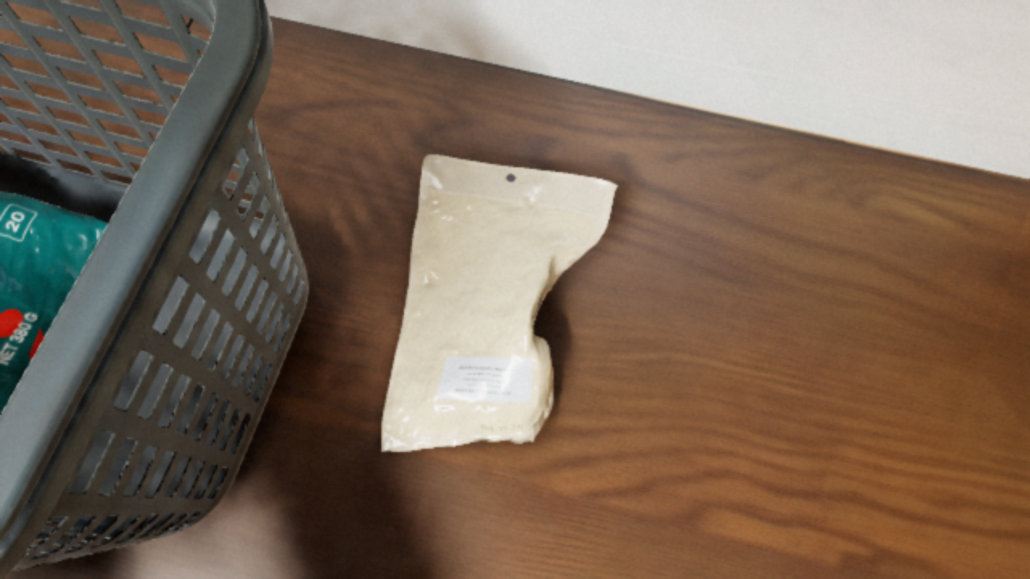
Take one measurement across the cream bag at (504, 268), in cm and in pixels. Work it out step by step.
True size ≈ 20.9 cm
Opposite edges: (478, 440), (521, 167)
Apparent size = sqrt((521 - 478)^2 + (440 - 167)^2) = 276 px
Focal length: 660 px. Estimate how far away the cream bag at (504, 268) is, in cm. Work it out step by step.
Depth = focal length * true size / apparent size = 660 * 20.9 / 276 = 50.0 cm
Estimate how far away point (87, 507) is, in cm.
27.3
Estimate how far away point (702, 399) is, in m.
0.495
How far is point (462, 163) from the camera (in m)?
0.519
